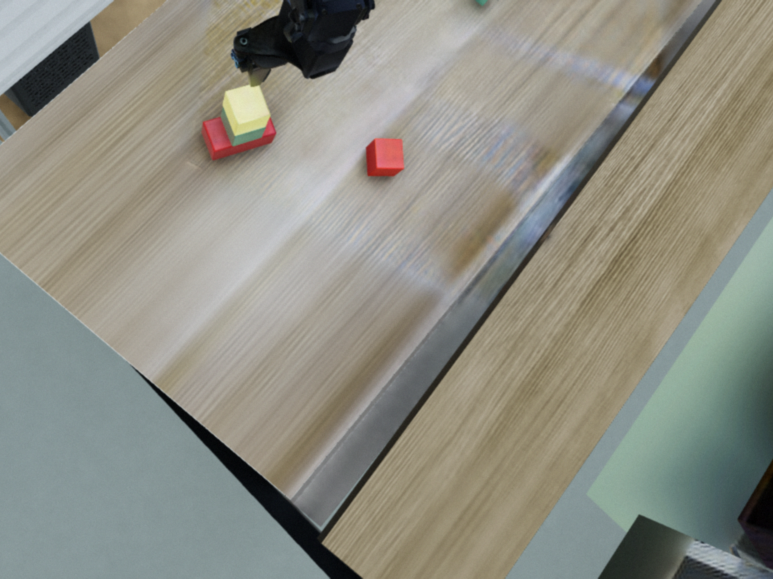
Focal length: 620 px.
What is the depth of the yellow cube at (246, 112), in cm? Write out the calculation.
Actual size ≈ 3.9 cm
Endpoints: (239, 87), (252, 130)
Apparent size = sqrt((252 - 239)^2 + (130 - 87)^2) = 45 px
Distance = focal length * actual size / apparent size = 620 * 3.9 / 45 = 53.7 cm
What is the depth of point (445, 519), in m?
0.481
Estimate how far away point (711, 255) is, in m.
0.575
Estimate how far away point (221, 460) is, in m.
0.637
